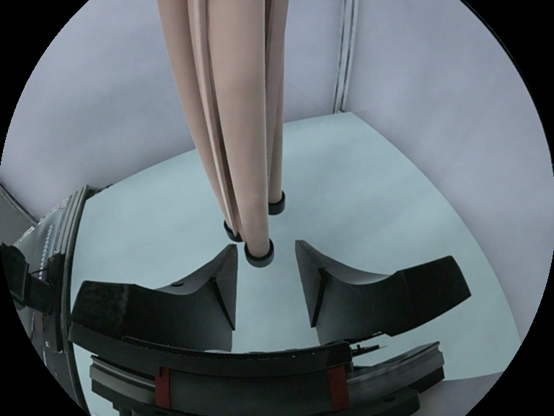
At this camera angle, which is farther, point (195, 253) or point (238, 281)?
point (195, 253)

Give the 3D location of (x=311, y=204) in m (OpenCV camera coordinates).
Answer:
(0.048, -0.006, 0.270)

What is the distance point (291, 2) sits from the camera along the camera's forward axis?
23.3 cm

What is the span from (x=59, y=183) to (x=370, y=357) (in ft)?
2.421

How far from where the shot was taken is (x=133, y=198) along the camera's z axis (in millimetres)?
293

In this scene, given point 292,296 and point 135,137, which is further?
point 135,137

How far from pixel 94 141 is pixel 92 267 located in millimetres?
282

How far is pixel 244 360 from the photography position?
2.2 cm

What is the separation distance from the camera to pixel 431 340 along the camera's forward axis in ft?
0.468

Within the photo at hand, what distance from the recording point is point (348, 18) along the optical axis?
259mm

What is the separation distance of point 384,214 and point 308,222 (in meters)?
0.116

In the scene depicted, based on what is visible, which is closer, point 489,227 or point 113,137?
point 489,227

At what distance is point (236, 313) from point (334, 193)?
21.0 centimetres

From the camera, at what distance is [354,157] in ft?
1.077

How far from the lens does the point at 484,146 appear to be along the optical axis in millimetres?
167

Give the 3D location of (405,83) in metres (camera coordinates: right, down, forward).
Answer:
(0.257, -0.248, 0.267)

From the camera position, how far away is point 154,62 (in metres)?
0.241
